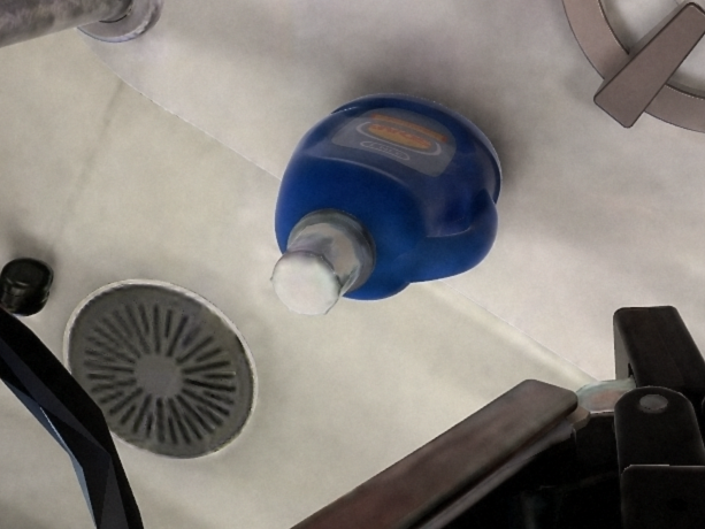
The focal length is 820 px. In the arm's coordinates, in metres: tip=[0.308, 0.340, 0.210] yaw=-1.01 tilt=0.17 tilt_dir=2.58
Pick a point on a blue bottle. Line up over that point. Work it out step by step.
Blue bottle: pixel (444, 199)
Going straight down, the gripper lands at: (630, 138)
Offset right in the image ~ -0.062 m
Offset up in the image ~ -0.003 m
Image right, in the arm's axes = (cos(yaw), sin(yaw)) = (cos(-1.01), sin(-1.01)) = (0.532, -0.847)
Image up, in the arm's axes = (-sin(yaw), cos(yaw)) = (0.847, 0.532)
Move = offset right * image right + offset up * image up = -0.062 * (0.532, -0.847) + (-0.003) * (0.847, 0.532) = (-0.036, 0.051) m
New position = tip + move = (0.308, 0.340) + (-0.036, 0.051) = (0.272, 0.391) m
Length of the move = sqrt((-0.036)**2 + 0.051**2) = 0.062 m
Lined up to begin with (within 0.02 m)? 0.062 >= 0.02, so no
